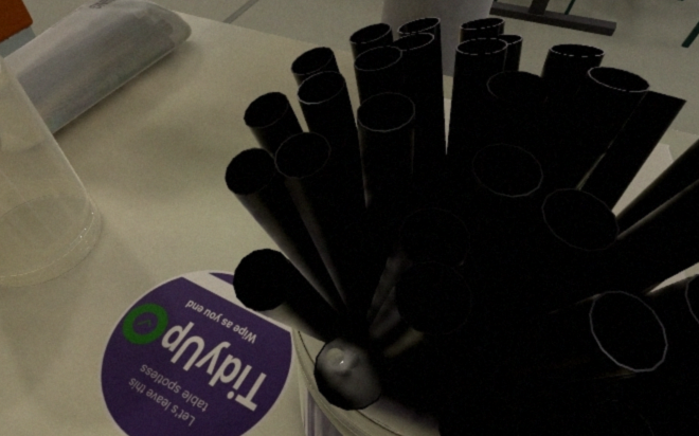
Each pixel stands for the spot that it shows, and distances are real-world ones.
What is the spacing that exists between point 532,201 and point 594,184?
5.7 cm

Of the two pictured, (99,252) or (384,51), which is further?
(99,252)

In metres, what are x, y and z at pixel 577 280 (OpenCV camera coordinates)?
(0.049, 0.014, 0.096)

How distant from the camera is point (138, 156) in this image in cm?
36.4

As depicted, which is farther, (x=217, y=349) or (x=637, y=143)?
(x=217, y=349)

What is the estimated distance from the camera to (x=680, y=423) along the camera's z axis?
61 mm

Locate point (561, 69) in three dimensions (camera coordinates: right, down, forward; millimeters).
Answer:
(48, -34, 107)

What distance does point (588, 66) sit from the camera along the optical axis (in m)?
0.105

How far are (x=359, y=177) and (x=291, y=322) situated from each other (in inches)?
1.82

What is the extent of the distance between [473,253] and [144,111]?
1.357ft

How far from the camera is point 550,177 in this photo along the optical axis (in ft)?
0.256

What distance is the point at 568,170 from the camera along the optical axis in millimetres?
76

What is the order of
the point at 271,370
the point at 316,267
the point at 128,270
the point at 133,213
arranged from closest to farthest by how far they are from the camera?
the point at 316,267, the point at 271,370, the point at 128,270, the point at 133,213

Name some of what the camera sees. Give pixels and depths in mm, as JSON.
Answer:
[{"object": "clear jar", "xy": [18, 179], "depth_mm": 222}, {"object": "black straw", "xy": [559, 432], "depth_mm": 60}]

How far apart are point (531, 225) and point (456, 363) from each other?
1.53 inches

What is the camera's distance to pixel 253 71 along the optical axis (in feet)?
1.524

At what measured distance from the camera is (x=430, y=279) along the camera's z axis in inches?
2.75

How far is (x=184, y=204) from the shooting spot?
32.9 centimetres
